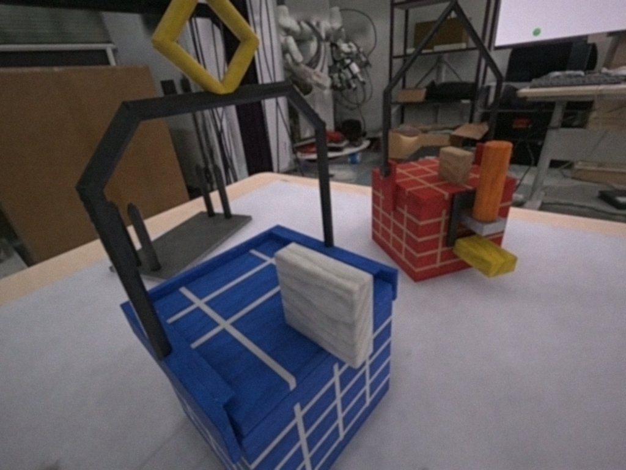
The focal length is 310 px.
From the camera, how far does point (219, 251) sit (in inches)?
11.09

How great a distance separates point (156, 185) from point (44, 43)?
701mm

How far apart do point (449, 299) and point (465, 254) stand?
31 mm

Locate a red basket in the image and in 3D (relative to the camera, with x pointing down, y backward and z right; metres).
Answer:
(435, 243), at (0.006, -0.205, 0.082)

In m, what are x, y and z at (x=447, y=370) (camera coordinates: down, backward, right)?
(0.068, -0.155, 0.068)

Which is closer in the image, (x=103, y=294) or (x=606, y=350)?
(x=606, y=350)

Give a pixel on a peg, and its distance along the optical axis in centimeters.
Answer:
[491,197], 17.4 centimeters

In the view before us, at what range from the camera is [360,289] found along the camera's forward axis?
2.92 inches

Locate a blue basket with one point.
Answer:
[285,437]

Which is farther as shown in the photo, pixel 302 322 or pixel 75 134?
pixel 75 134

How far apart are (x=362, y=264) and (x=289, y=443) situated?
6.5cm

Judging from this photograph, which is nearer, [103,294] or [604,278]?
[604,278]

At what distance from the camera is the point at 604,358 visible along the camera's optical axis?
153mm

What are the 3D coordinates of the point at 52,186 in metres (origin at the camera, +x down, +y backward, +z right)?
(-0.205, -1.297, -1.099)

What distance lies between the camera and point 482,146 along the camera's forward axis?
223 mm

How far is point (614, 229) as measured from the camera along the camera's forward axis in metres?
0.293

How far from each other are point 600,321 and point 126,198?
172.1cm

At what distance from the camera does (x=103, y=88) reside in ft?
4.486

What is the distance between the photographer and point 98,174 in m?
0.066

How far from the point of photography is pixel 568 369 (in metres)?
0.149

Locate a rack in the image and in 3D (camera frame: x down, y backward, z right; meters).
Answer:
(201,230), at (-0.005, -0.313, -0.114)
